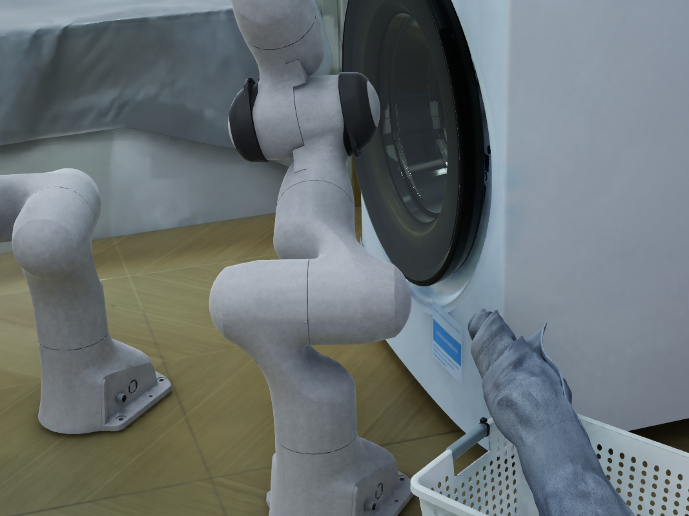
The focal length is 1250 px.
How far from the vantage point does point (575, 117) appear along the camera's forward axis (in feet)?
5.359

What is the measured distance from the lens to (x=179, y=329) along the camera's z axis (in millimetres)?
2295

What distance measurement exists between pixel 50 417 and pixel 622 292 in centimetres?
90.1

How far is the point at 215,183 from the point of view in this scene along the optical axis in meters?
2.748

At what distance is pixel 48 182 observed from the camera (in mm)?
1887

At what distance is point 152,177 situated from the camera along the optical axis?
269.7 cm

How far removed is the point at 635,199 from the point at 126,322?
1031 millimetres

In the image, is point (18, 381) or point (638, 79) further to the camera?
point (18, 381)

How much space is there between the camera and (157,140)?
2.669 meters

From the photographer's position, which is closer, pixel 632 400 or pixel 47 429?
pixel 632 400

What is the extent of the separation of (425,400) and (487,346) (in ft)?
1.534

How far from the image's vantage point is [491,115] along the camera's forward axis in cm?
162.4

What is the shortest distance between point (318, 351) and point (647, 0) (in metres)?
0.886

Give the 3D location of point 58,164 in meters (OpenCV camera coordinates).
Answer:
(-0.601, -0.197, 2.621)

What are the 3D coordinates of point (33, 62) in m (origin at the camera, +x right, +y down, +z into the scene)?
(-0.626, -0.394, 2.511)

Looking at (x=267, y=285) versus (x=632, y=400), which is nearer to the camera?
(x=267, y=285)

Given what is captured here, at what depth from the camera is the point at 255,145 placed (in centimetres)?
176.8
